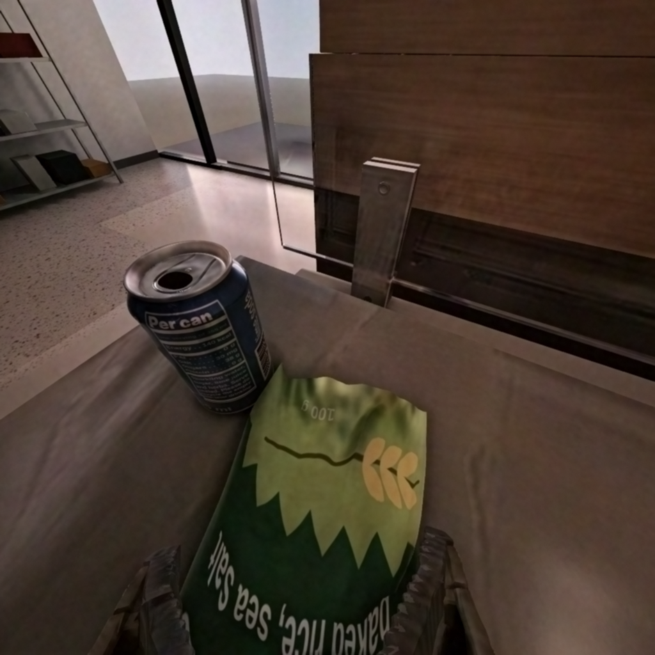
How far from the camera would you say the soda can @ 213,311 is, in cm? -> 12.9 cm
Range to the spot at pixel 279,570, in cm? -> 9.9 cm
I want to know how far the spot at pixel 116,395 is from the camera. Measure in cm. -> 21.4 cm
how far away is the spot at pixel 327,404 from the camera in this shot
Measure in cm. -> 14.2 cm
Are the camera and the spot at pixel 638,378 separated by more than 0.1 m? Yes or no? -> Yes
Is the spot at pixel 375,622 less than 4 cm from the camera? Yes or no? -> No
